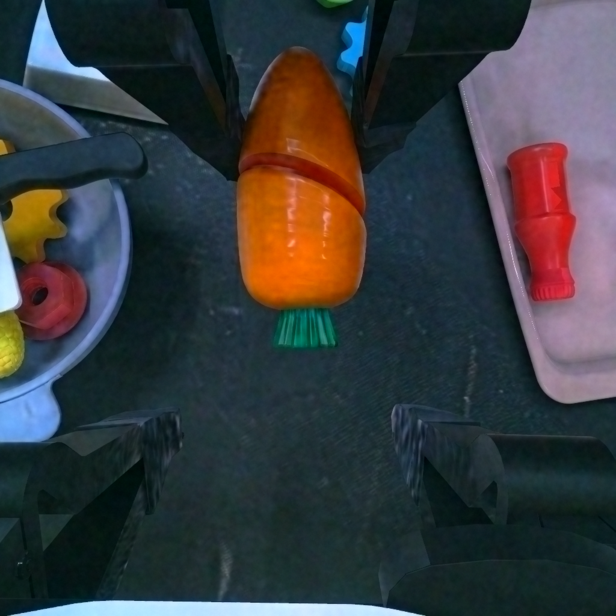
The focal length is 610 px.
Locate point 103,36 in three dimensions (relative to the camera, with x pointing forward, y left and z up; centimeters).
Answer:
(10.5, 3.5, 4.7)

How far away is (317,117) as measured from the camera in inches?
6.02

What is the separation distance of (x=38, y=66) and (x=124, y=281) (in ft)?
0.341

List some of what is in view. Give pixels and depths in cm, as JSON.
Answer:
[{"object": "orange toy carrot", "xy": [284, 206], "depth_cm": 15.0}, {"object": "red cylindrical toy", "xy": [551, 228], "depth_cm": 28.4}, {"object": "cleaver", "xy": [107, 162], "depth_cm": 21.3}]

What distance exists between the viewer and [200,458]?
273 millimetres

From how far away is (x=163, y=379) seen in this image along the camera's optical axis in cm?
27.3

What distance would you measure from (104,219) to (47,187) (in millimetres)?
45

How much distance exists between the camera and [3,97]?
0.229 metres

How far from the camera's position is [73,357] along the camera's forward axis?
0.216 meters

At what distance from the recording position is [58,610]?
6.3cm

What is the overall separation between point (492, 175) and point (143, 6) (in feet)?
0.746

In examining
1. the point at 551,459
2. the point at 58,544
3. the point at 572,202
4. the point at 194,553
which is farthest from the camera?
the point at 572,202

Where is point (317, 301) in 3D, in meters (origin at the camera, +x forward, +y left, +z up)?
(0.155, -0.002, 0.002)

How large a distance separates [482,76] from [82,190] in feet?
0.676

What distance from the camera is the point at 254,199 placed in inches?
6.06

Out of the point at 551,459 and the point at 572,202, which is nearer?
the point at 551,459

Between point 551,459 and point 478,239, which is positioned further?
point 478,239

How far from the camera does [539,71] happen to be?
12.60 inches
